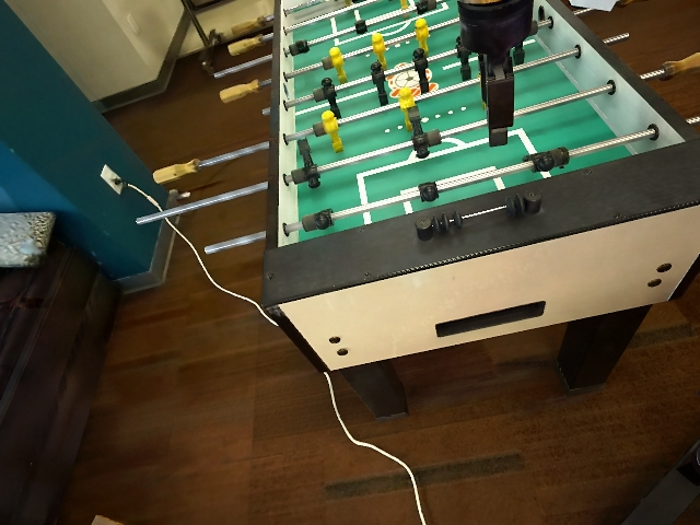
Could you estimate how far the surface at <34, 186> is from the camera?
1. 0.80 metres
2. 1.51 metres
2
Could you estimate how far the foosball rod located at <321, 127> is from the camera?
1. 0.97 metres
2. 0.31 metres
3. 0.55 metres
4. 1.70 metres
1
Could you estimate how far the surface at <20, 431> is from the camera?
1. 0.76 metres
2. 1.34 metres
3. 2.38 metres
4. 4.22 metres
2
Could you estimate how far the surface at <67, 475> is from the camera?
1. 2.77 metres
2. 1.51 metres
2
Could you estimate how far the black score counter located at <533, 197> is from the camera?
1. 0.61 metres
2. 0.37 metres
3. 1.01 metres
1
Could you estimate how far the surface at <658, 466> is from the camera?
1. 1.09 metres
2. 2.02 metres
1
